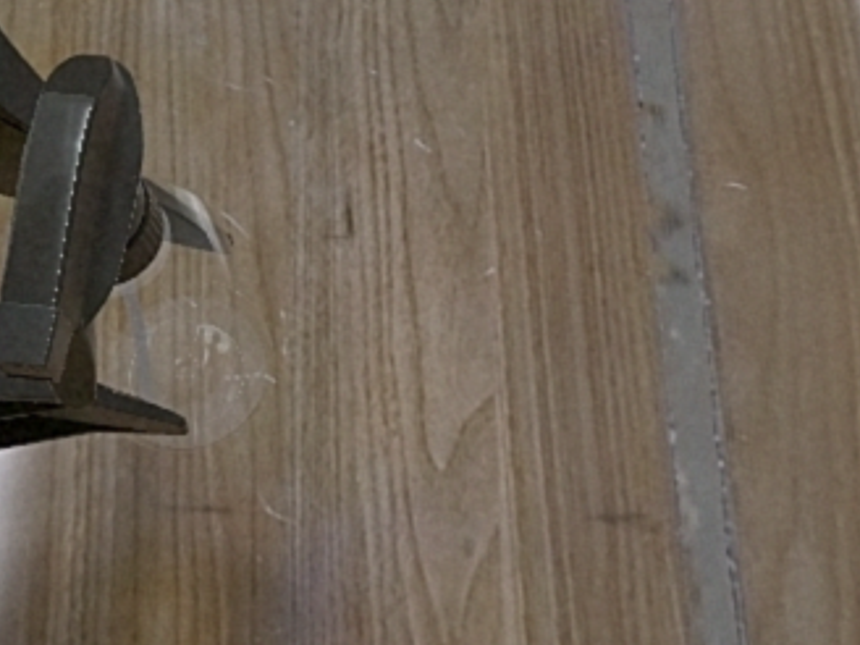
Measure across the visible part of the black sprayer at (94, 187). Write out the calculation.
Real span ≈ 8.9 cm
Endpoints: (56, 398), (117, 60)
Span in pixels = √((117 − 56)² + (398 − 60)²) = 343 px
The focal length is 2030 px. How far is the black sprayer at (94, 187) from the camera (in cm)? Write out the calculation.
Depth = focal length × real span / span in pixels = 2030 × 8.9 / 343 = 52.7 cm
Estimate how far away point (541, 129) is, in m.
0.86
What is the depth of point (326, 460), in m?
0.77
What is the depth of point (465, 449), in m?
0.78
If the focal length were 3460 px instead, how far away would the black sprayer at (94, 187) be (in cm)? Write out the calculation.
Depth = focal length × real span / span in pixels = 3460 × 8.9 / 343 = 89.8 cm
